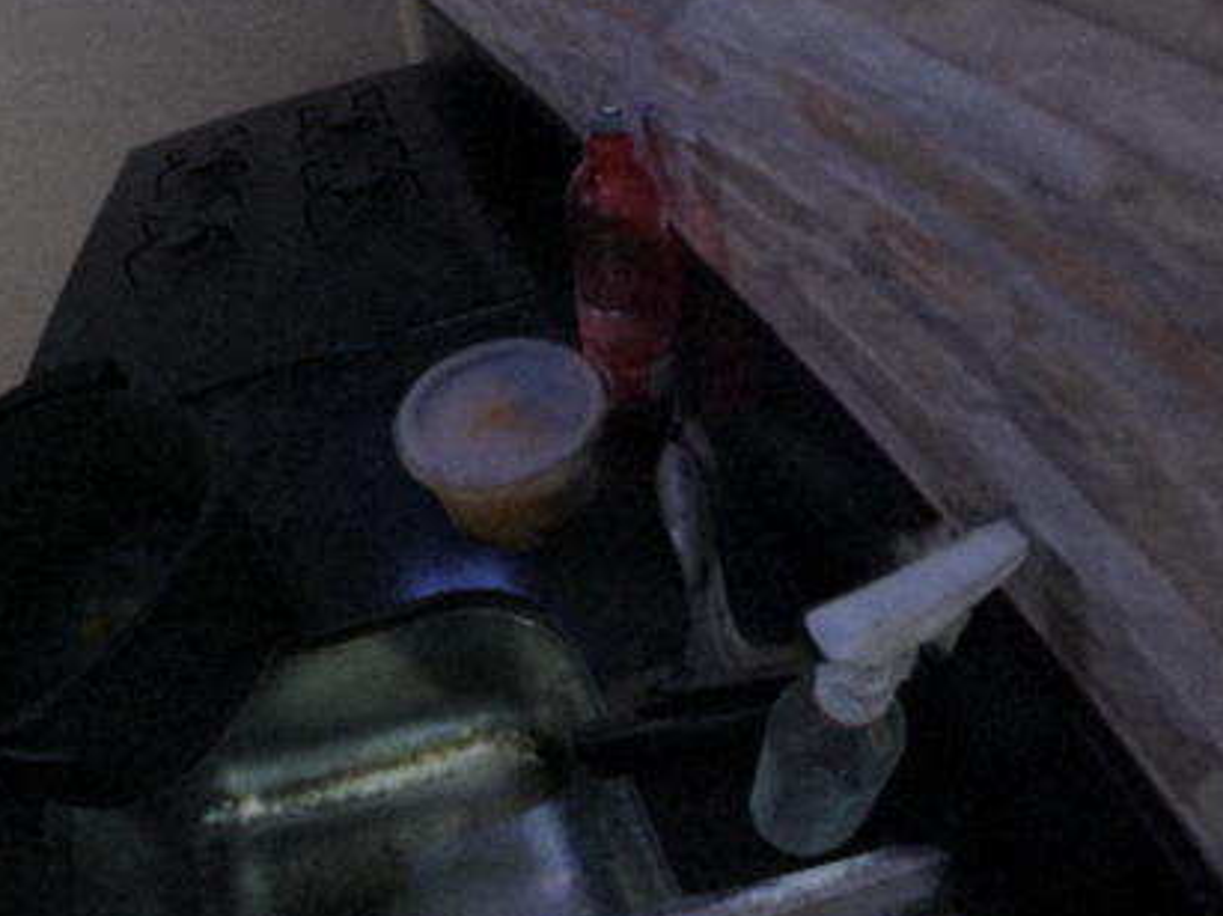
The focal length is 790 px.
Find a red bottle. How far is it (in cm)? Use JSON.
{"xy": [602, 257], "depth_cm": 42.5}
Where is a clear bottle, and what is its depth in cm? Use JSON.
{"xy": [795, 801], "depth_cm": 25.0}
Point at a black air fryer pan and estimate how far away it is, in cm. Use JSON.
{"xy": [69, 584], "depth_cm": 44.2}
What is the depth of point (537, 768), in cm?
48.6
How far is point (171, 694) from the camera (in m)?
0.318
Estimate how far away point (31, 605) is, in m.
0.429
